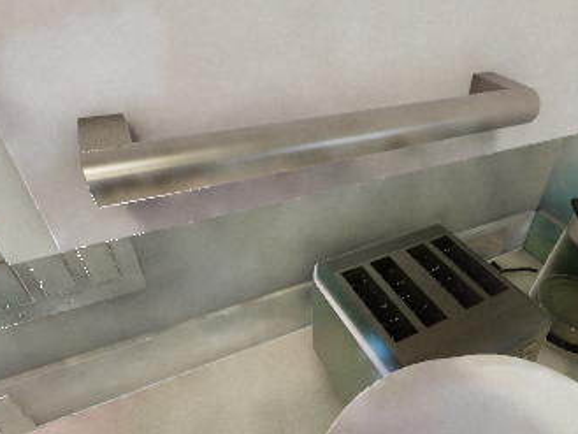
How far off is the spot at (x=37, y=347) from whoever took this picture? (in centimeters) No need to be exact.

58

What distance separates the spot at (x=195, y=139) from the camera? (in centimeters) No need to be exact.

13

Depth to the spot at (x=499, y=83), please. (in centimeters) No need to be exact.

17

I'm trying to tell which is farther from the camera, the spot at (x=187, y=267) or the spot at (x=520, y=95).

spot at (x=187, y=267)

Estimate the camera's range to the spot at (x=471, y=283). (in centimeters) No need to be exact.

52

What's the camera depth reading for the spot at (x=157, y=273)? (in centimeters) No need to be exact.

58

